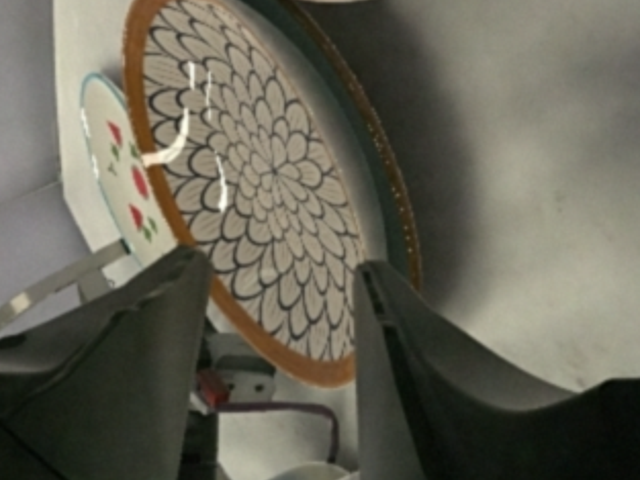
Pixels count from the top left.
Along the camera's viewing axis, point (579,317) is 190 millimeters out.
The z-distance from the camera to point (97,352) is 78 millimeters.
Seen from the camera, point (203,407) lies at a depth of 338 millimeters.
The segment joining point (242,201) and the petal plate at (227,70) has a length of 81 millimeters.
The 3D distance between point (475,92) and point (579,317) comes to 85 millimeters.
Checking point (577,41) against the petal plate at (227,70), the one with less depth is point (577,41).
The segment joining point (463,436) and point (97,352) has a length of 49 millimeters.
